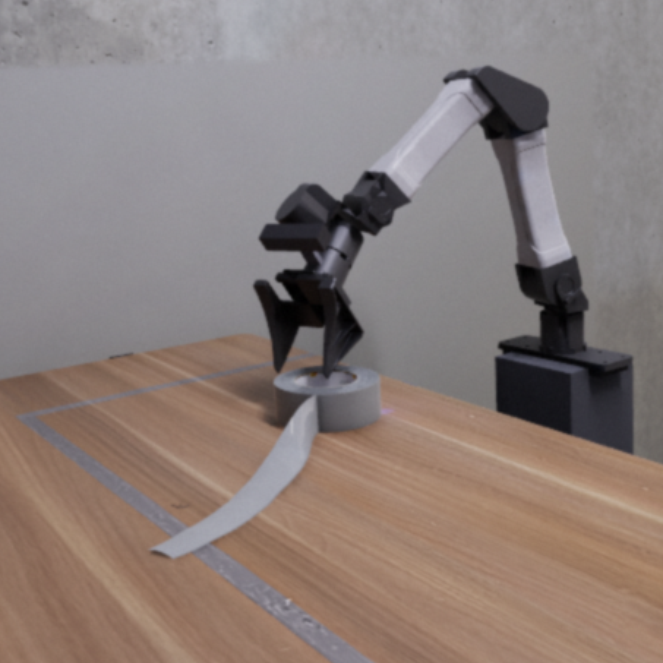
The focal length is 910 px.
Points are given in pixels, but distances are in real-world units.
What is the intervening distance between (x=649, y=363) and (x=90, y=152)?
1.528 m

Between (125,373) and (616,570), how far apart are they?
86.8 centimetres

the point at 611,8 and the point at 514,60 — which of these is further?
the point at 611,8

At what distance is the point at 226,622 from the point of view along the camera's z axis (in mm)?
701

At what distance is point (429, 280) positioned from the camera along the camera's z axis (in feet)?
6.272

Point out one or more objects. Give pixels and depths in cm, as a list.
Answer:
- grey duct tape [318, 398]: 110.3 cm

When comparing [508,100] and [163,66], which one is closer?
[508,100]

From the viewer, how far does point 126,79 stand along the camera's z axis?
1.472 metres

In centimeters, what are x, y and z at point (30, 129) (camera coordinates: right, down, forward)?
(-47.7, -31.9, 139.4)

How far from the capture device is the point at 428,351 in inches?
76.31

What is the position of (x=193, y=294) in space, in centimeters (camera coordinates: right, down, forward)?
(-24.5, -6.5, 160.5)

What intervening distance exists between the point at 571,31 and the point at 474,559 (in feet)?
5.152

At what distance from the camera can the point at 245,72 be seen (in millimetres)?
1596

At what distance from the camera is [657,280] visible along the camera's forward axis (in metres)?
2.330

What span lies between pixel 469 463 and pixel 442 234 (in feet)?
3.207

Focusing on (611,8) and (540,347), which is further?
(611,8)

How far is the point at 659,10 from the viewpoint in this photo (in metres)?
2.194

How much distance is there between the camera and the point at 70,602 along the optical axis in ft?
2.415
